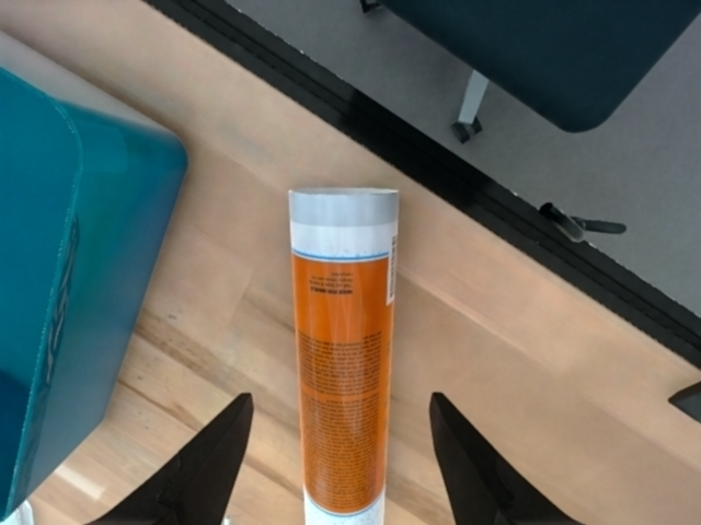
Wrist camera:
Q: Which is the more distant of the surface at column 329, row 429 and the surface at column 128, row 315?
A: The surface at column 128, row 315.
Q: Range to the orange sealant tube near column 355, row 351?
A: 13.4cm.
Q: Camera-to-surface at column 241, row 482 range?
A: 23.8cm.
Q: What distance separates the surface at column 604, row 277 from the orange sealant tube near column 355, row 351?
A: 13.0cm.
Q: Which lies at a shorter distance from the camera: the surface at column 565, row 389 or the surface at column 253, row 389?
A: The surface at column 565, row 389.
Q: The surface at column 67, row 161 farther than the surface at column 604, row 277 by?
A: 2.7cm.
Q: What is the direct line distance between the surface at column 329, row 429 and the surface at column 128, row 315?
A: 14.2cm.
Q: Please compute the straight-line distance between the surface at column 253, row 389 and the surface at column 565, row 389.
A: 18.8cm.
